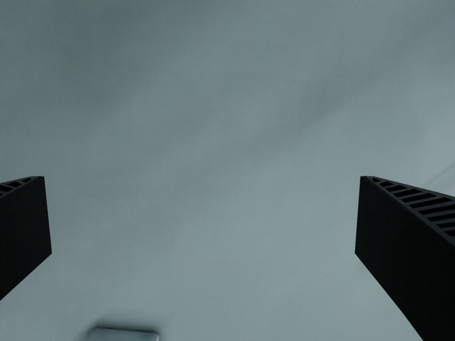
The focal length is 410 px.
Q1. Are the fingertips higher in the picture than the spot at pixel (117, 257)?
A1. Yes.

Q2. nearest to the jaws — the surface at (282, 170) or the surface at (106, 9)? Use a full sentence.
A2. Measured against the surface at (282, 170) and the surface at (106, 9), the gripper tips sit closer to the surface at (282, 170).

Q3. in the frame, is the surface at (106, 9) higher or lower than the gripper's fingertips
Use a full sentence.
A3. The surface at (106, 9) is higher in the frame.

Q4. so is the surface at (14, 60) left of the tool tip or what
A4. yes

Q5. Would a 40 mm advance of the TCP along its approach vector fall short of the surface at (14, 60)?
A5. yes

